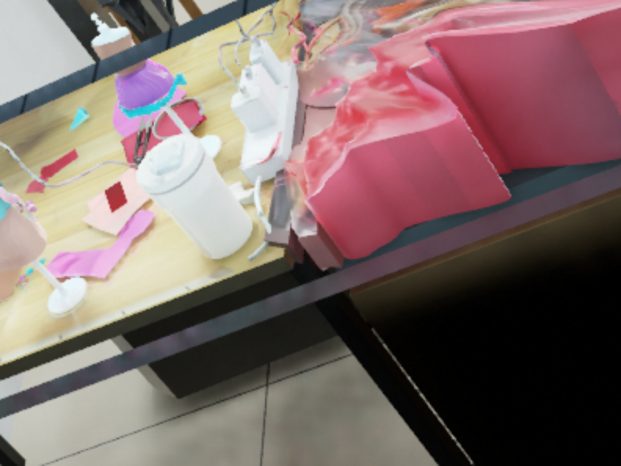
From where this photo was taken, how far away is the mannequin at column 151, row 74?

About 238 cm from the camera.

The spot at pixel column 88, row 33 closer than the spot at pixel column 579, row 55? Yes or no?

No.

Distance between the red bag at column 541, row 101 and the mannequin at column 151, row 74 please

It comes to 57 cm.

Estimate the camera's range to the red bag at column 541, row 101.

That's 209 cm.

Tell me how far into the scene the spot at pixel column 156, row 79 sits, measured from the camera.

I'd estimate 238 cm.

